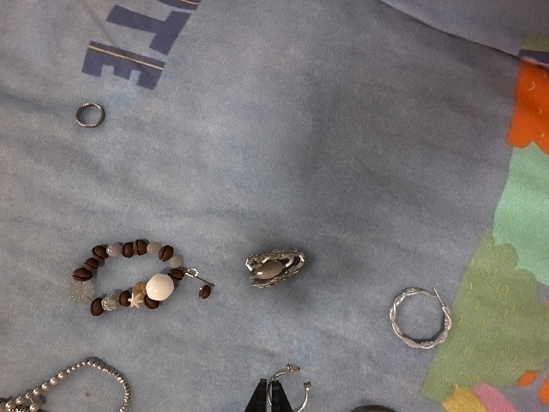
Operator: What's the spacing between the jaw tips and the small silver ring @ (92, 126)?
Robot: approx. 20.4 cm
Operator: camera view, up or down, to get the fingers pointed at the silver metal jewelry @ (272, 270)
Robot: up
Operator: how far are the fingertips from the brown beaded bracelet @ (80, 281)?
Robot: approx. 14.7 cm
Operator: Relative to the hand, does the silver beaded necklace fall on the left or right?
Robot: left
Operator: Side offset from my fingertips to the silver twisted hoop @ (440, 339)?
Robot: right: 11.6 cm
